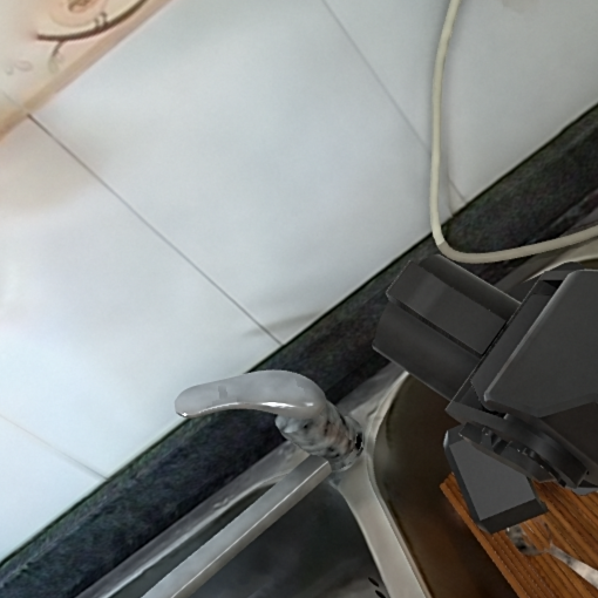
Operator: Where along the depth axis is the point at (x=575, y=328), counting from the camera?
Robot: 12.0 inches
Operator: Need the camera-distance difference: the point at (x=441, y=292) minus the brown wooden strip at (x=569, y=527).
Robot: -12.8 inches
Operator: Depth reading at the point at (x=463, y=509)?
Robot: 29.5 inches
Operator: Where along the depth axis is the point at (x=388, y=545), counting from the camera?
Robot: 26.8 inches
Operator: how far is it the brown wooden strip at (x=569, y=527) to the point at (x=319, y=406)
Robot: 9.0 inches
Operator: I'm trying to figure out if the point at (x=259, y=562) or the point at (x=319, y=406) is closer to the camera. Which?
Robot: the point at (x=319, y=406)
